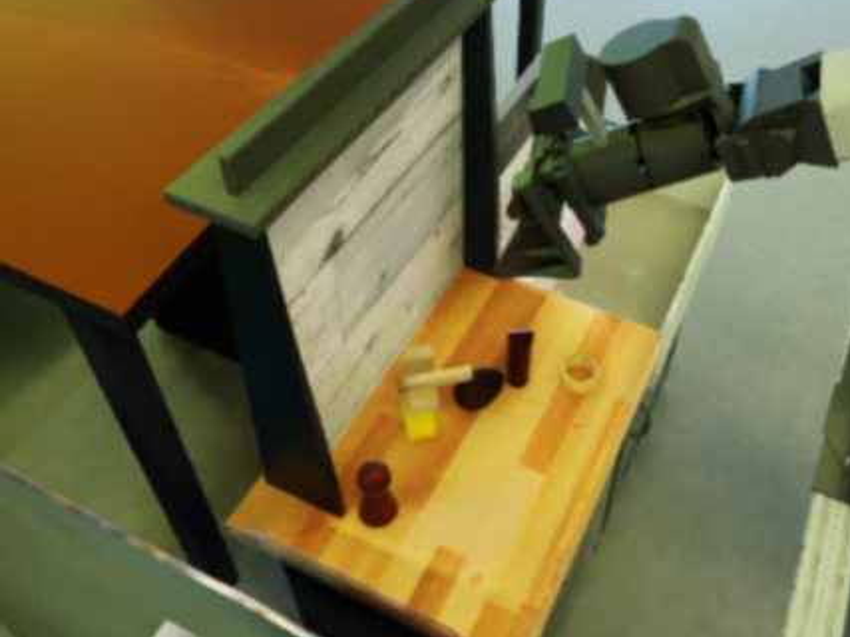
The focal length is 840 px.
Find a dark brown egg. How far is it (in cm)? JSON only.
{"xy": [486, 377], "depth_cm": 84.6}
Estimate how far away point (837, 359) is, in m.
1.610
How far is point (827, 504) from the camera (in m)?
0.738
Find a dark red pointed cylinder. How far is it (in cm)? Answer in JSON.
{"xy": [520, 359], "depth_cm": 84.8}
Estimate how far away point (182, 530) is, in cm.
110.2
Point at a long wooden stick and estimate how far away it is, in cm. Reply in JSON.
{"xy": [458, 371], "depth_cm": 79.1}
